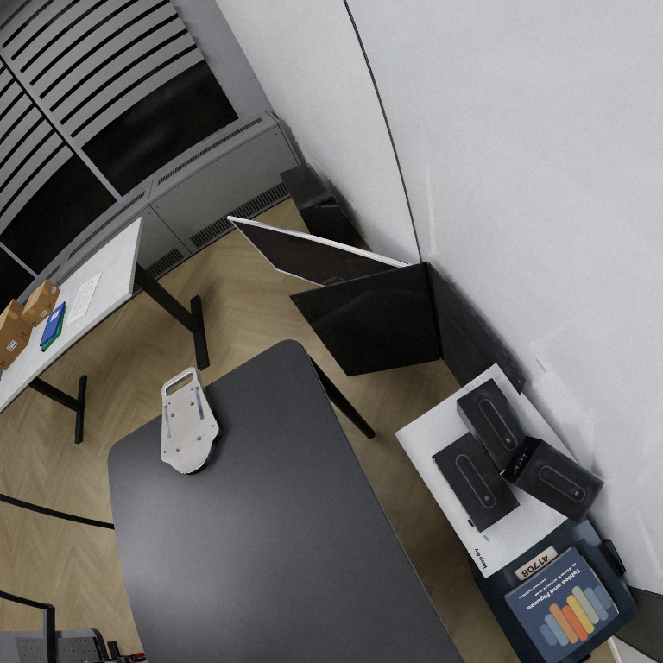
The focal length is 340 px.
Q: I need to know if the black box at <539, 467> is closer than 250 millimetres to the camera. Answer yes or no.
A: no
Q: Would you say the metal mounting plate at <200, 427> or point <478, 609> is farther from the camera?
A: point <478, 609>
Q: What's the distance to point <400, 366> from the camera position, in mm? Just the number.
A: 1490
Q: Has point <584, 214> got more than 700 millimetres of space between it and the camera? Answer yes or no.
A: no
